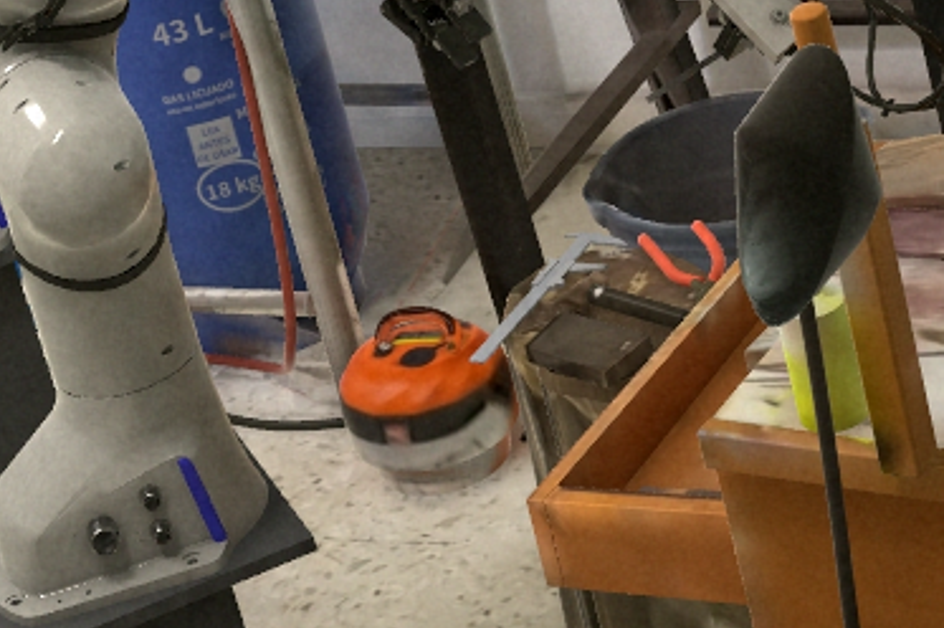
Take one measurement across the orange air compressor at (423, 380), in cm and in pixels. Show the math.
True size ~ 20.6 cm
Endpoints: (404, 306), (451, 490)
Size in the image = sqrt((451 - 404)**2 + (490 - 306)**2) = 190 px
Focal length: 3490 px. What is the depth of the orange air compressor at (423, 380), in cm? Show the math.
Distance = focal length * true size / size in the image = 3490 * 20.6 / 190 = 378.4 cm
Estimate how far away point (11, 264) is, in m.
3.133
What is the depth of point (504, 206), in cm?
371.6
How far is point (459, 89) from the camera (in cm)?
366.2
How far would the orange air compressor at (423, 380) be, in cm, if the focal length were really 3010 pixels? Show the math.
Distance = focal length * true size / size in the image = 3010 * 20.6 / 190 = 326.3 cm
